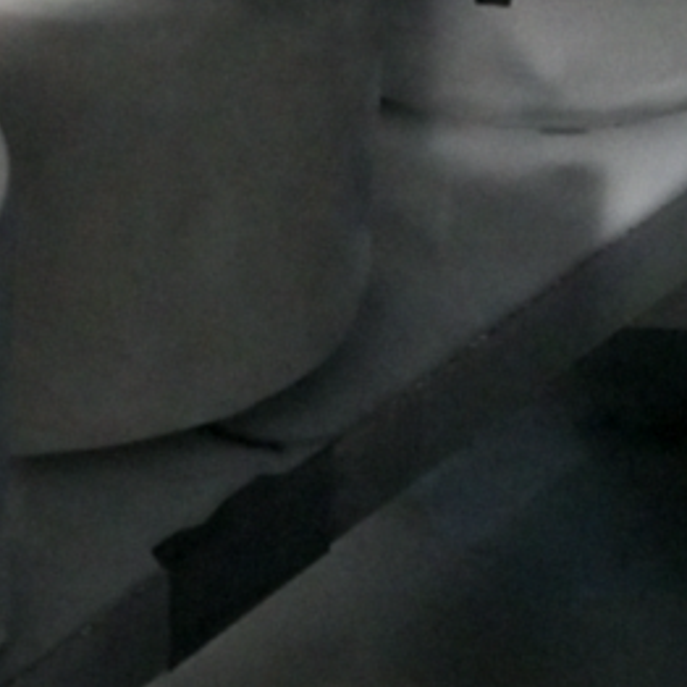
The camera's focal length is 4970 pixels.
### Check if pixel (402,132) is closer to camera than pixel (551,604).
Yes.

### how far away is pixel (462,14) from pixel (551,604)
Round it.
Straight-line distance, pixel (551,604) to pixel (462,14): 41 inches.

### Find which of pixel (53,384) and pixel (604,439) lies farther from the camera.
Of pixel (53,384) and pixel (604,439), the one with the larger depth is pixel (604,439).

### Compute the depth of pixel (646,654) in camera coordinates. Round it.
The estimated depth of pixel (646,654) from the camera is 79 inches.

